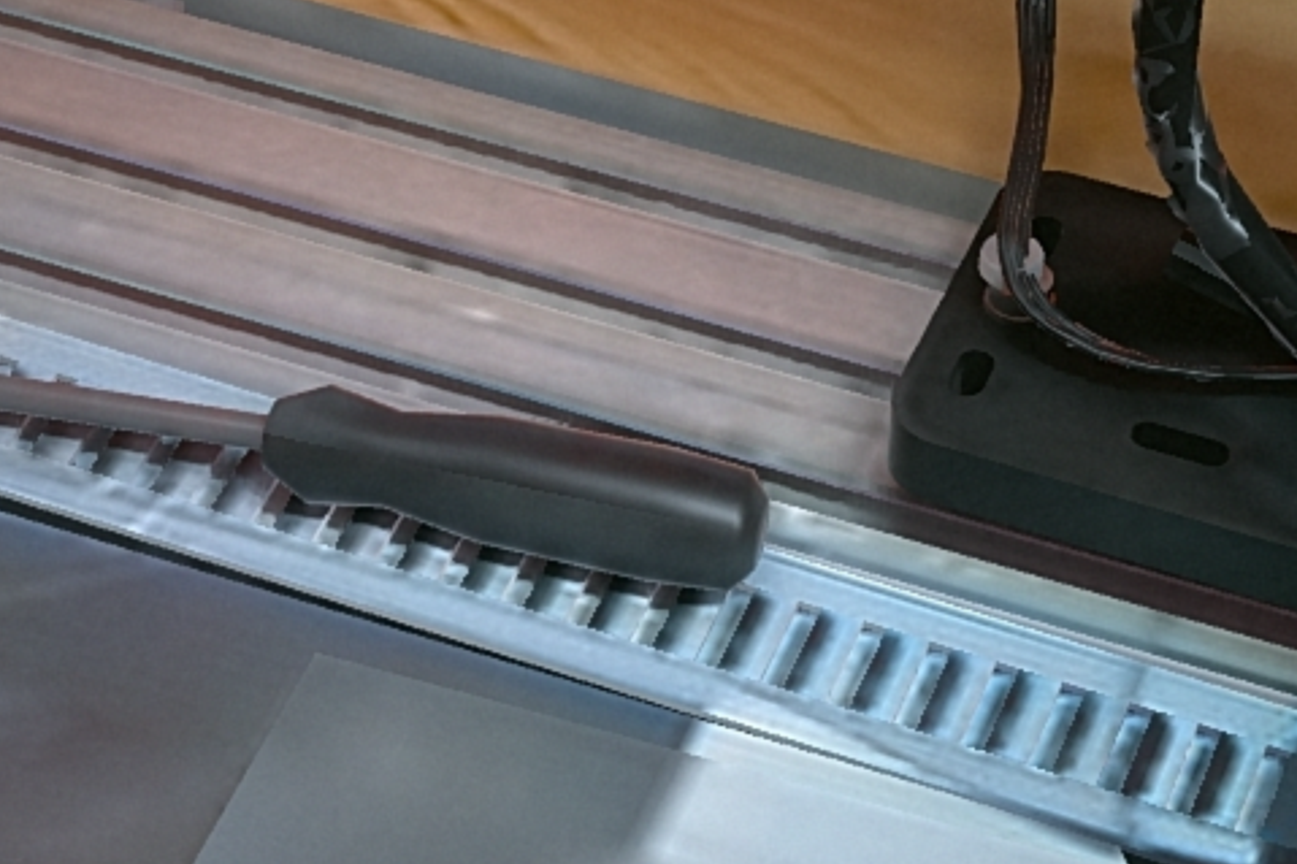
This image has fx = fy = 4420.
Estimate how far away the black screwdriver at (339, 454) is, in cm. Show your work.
Physical size ~ 1.8 cm
Opposite edges: (330, 503), (352, 393)
Apparent size = sqrt((352 - 330)**2 + (503 - 393)**2) = 112 px
Depth = focal length * physical size / apparent size = 4420 * 1.8 / 112 = 71.0 cm
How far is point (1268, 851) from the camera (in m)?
0.676
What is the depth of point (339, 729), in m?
0.687
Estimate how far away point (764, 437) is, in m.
0.739
